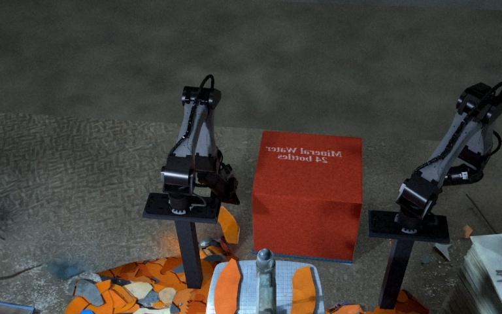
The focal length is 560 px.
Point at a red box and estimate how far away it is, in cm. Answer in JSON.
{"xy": [317, 210], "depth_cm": 174.0}
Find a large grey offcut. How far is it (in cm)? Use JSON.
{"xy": [81, 291], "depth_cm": 184.5}
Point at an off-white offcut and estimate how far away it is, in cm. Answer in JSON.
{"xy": [134, 288], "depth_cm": 184.2}
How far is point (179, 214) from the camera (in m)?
1.539
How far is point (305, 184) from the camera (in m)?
1.750
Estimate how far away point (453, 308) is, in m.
1.565
